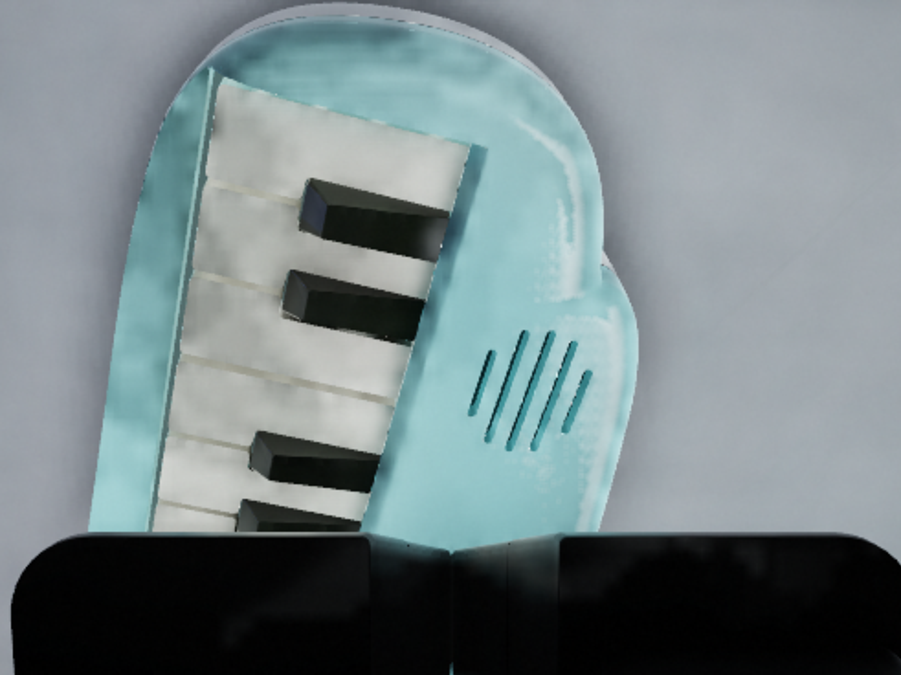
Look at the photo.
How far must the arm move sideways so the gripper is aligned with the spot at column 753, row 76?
My estimate is 48 millimeters to the right.

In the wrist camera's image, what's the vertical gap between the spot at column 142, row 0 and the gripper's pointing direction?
Nudge it 87 millimeters up.

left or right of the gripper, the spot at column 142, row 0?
Left, that's it.

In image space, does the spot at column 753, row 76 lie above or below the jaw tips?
The spot at column 753, row 76 appears above the jaw tips in the photo.

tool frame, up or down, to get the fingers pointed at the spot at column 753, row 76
Move up.

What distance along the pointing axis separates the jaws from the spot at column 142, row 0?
Roughly 8 millimeters ahead of the tips.

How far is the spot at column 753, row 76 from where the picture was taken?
Approximately 154 millimeters.

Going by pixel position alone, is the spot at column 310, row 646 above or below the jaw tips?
The spot at column 310, row 646 appears below the jaw tips in the frame.

